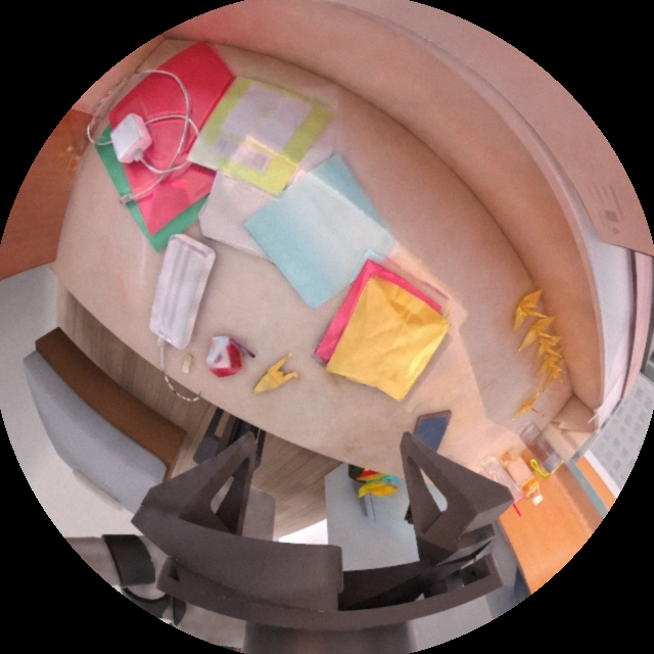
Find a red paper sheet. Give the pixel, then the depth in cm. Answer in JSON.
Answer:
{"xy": [208, 94], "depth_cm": 17.5}

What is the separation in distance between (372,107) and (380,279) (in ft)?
0.799

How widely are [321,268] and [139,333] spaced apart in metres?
0.331

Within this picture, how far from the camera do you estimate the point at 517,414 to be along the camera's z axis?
0.441m

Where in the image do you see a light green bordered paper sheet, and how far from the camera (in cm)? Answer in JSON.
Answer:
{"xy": [252, 118], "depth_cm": 19.9}

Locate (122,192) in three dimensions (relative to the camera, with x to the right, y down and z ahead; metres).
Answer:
(-0.319, -0.210, 0.217)

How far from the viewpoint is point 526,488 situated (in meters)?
0.381

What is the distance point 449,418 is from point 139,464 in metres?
1.709

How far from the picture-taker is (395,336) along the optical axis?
12.55 inches

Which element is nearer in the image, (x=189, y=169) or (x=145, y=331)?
(x=189, y=169)

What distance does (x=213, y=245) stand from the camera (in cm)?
27.1

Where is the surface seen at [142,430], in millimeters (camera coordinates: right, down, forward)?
(-1282, 721, 1142)

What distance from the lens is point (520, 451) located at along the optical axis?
550 mm

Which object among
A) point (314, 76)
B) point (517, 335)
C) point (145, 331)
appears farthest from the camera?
point (517, 335)

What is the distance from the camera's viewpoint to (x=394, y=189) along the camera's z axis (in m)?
0.255

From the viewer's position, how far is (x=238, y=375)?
0.349 m

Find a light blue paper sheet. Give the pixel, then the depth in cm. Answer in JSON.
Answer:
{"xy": [330, 215], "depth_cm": 26.2}

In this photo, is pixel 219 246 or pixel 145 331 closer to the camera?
pixel 219 246

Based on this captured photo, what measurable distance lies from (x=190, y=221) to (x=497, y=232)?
17.77 inches

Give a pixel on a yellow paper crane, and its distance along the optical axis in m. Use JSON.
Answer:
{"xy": [268, 382], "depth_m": 0.341}

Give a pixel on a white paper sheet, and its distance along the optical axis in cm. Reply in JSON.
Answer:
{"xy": [230, 199], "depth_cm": 24.4}

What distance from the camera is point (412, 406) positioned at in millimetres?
393

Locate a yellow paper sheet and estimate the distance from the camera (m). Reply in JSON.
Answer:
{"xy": [390, 316], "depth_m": 0.307}
